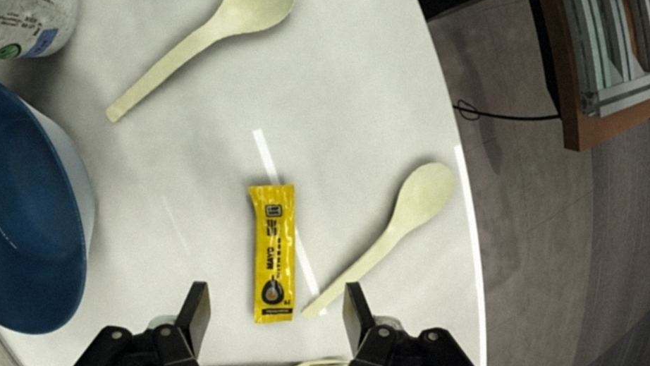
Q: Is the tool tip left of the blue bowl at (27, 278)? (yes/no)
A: No.
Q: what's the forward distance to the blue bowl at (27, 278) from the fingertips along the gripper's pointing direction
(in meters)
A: 0.035 m.
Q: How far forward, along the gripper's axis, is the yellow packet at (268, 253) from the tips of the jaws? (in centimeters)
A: 5.2 cm.
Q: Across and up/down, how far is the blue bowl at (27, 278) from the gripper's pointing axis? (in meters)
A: 0.195 m to the left, 0.033 m down.
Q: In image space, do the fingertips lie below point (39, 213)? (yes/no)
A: Yes.
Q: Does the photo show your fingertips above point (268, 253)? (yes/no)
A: No.
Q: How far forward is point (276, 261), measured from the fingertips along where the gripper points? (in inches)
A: 2.0 in.
